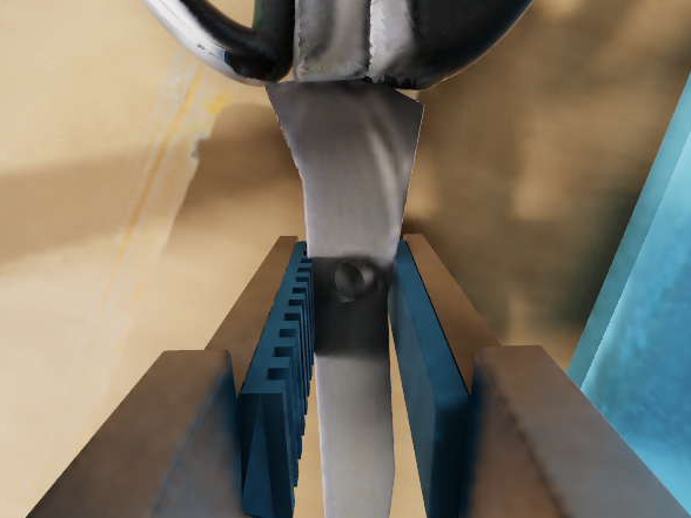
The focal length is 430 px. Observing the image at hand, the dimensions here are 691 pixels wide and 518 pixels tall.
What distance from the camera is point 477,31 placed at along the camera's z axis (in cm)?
6.6

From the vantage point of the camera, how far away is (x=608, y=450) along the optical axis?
0.082 feet

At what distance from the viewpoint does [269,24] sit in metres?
0.07

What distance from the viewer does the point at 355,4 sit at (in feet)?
0.21

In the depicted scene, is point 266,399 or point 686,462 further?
point 686,462

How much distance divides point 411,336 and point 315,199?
31 mm

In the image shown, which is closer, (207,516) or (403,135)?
(207,516)

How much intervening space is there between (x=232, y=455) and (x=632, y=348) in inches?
2.78

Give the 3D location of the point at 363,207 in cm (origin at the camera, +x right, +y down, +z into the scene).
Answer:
(0.3, -0.9, 7.3)

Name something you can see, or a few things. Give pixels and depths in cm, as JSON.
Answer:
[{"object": "black scissors", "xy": [342, 128], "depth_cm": 7.2}]

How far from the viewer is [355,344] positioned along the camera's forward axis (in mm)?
75

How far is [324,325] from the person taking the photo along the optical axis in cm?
7.5

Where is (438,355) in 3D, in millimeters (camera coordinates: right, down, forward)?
(10, 10, 45)

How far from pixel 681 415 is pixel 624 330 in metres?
0.01

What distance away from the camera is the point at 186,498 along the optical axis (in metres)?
0.03

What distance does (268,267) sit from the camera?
6.9 cm
